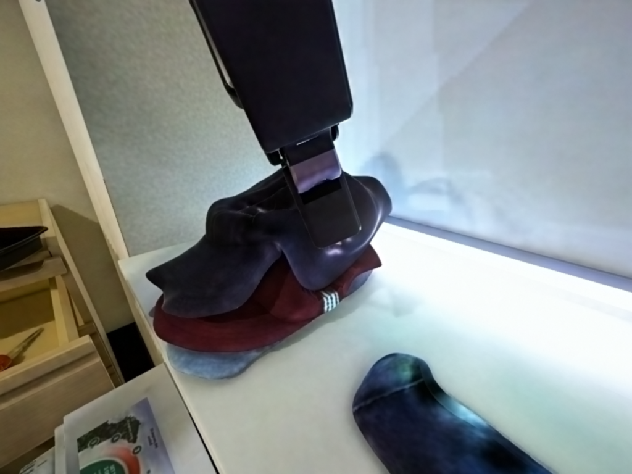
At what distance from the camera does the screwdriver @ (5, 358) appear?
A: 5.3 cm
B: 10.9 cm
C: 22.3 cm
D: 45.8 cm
D

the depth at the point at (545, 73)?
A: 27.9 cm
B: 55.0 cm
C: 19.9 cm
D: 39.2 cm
A

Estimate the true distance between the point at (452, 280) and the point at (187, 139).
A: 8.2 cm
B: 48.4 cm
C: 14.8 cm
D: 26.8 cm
B

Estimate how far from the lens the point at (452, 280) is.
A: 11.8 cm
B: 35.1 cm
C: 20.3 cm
B

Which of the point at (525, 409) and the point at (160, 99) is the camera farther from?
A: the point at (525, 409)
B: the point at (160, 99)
B

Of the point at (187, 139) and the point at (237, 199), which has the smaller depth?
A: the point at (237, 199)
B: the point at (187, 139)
A

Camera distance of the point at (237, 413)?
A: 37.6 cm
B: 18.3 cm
B

